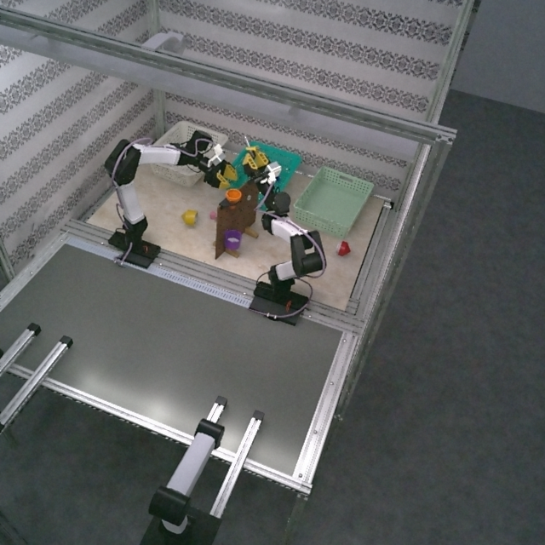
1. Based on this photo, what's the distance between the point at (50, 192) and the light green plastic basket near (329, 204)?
1.15 metres
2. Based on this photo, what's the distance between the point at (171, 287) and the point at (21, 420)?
1.05 metres
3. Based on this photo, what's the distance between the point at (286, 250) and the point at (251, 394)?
0.67 metres
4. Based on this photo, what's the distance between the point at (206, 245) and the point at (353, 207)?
0.70 metres
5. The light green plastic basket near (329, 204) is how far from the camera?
2.37 metres
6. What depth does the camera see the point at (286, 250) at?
2.16 metres
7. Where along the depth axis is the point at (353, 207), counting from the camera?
2.38 metres
